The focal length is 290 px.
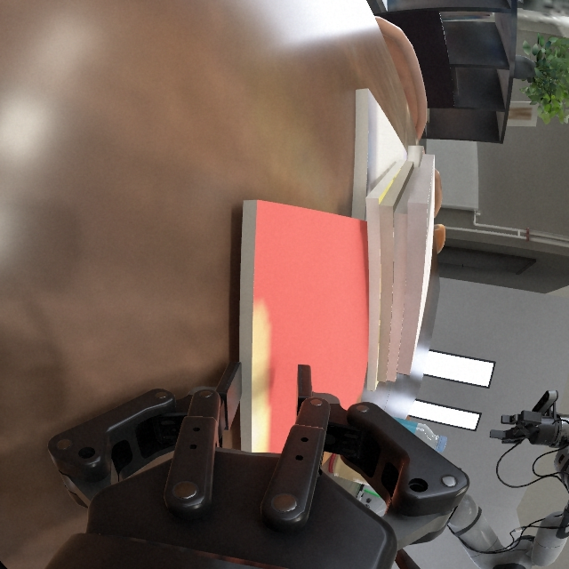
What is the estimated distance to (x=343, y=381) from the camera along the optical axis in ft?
0.910

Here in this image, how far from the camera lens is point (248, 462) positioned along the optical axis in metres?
0.079

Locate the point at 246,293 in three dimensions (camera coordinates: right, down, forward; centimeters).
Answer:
(-1.9, 0.5, 14.9)

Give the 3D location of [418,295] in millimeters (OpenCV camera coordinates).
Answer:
(128, 11, 260)

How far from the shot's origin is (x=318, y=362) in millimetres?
221

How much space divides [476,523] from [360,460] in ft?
3.088

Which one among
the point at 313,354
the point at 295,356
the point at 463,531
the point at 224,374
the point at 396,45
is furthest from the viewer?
the point at 463,531

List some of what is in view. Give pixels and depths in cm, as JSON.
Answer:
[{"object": "thin book", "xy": [384, 185], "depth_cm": 26.4}]

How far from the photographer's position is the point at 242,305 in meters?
0.152

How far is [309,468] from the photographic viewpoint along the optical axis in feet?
0.229

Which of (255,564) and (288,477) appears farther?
(288,477)

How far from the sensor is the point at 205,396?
0.112 metres

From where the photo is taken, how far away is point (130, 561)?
0.023 m

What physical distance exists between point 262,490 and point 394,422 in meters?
0.055

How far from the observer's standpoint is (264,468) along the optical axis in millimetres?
77

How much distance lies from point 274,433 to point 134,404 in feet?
0.371

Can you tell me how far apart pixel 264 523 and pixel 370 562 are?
0.089 ft

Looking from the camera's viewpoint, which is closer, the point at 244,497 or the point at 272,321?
the point at 244,497
